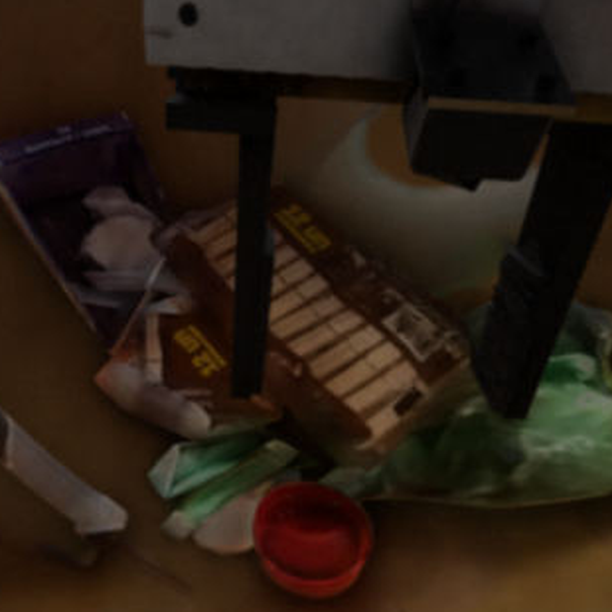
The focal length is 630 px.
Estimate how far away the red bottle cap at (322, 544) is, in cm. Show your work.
True span ≈ 5.1 cm
Edges: (255, 511), (363, 565)
Span in pixels = sqrt((363 - 255)^2 + (565 - 511)^2) = 121 px
Depth = focal length * true span / span in pixels = 630 * 5.1 / 121 = 26.6 cm
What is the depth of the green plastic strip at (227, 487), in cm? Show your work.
True span ≈ 7.0 cm
Edges: (164, 531), (287, 446)
Span in pixels = sqrt((287 - 164)^2 + (531 - 446)^2) = 150 px
Depth = focal length * true span / span in pixels = 630 * 7.0 / 150 = 29.4 cm
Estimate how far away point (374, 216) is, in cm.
36.0
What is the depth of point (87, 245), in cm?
34.4
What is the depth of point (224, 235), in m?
0.34
